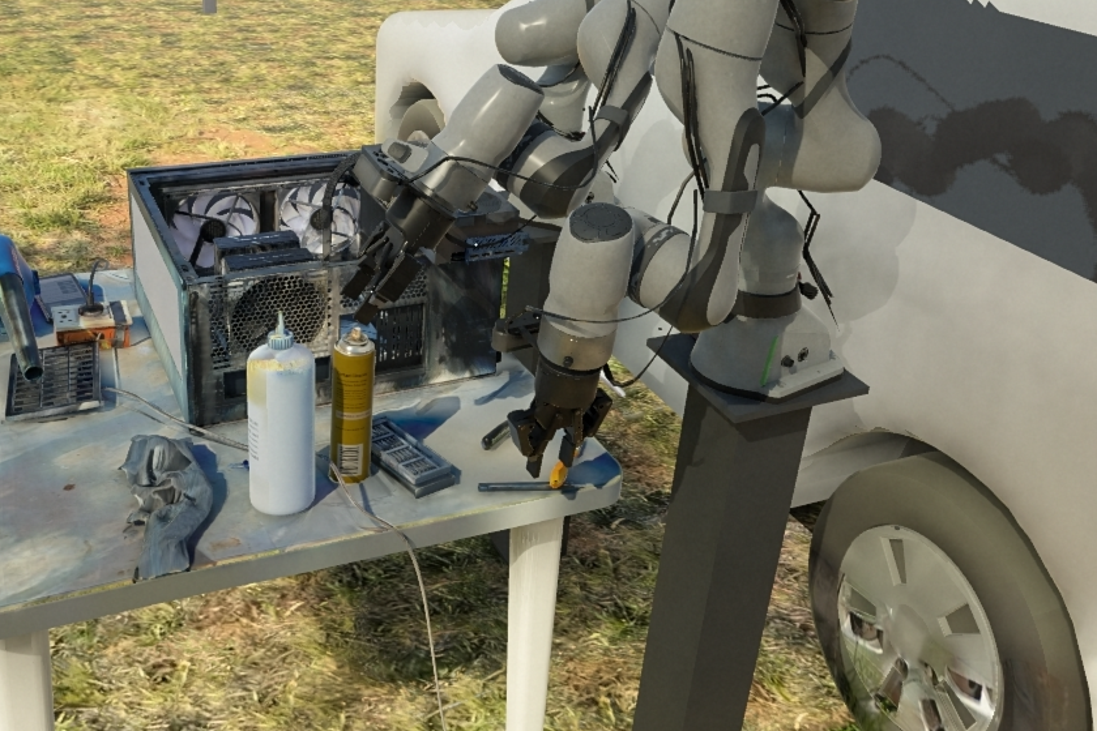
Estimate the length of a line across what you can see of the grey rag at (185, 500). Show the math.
True size ≈ 8.8 cm
Edge pixels: (138, 507), (212, 497)
Apparent size = √((212 − 138)² + (507 − 497)²) = 75 px
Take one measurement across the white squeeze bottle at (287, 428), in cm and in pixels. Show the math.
True size ≈ 7.9 cm
Edge pixels: (248, 428), (314, 428)
Apparent size = 314 − 248 = 66 px
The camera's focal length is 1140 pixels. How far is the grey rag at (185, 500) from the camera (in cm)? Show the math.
Distance = focal length × true size ÷ apparent size = 1140 × 8.8 ÷ 75 = 133.8 cm
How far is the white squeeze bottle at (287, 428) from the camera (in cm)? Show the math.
Distance = focal length × true size ÷ apparent size = 1140 × 7.9 ÷ 66 = 136.5 cm
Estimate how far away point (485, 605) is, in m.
2.357
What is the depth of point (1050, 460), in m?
1.621
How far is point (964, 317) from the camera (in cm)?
173.7
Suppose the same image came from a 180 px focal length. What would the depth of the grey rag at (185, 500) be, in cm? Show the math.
Distance = focal length × true size ÷ apparent size = 180 × 8.8 ÷ 75 = 21.1 cm
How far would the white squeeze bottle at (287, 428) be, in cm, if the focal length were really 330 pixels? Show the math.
Distance = focal length × true size ÷ apparent size = 330 × 7.9 ÷ 66 = 39.5 cm
